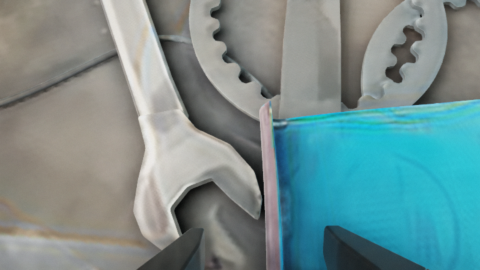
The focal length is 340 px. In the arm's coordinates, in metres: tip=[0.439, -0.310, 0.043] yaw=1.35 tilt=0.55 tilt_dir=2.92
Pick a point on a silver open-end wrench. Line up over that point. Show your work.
Silver open-end wrench: at (166, 134)
Going straight down, the gripper lands at: (257, 245)
Offset right in the image: about -0.035 m
Offset up in the image: about 0.043 m
Image right, in the arm's axes = (cos(yaw), sin(yaw)) = (cos(1.35), sin(1.35)) = (0.219, 0.976)
Image up, in the arm's axes = (-sin(yaw), cos(yaw)) = (-0.976, 0.219)
Move = offset right * image right + offset up * image up = -0.035 * (0.219, 0.976) + 0.043 * (-0.976, 0.219) = (-0.050, -0.025) m
Target = tip + move = (0.439, -0.310) + (-0.050, -0.025) = (0.389, -0.335) m
Distance to move = sqrt((-0.050)^2 + (-0.025)^2) = 0.056 m
Lined up before the move (within 0.02 m)? 0.056 >= 0.02, so no
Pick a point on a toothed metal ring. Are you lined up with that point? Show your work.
Toothed metal ring: at (430, 54)
Going straight down, the gripper lands at: (257, 245)
Offset right in the image: about 0.079 m
Offset up in the image: about 0.078 m
Image right, in the arm's axes = (cos(yaw), sin(yaw)) = (cos(1.35), sin(1.35)) = (0.219, 0.976)
Image up, in the arm's axes = (-sin(yaw), cos(yaw)) = (-0.976, 0.219)
Move = offset right * image right + offset up * image up = 0.079 * (0.219, 0.976) + 0.078 * (-0.976, 0.219) = (-0.059, 0.094) m
Target = tip + move = (0.439, -0.310) + (-0.059, 0.094) = (0.380, -0.216) m
Distance to move = sqrt((-0.059)^2 + 0.094^2) = 0.111 m
Lined up (within 0.02 m)? 0.111 >= 0.02, so no
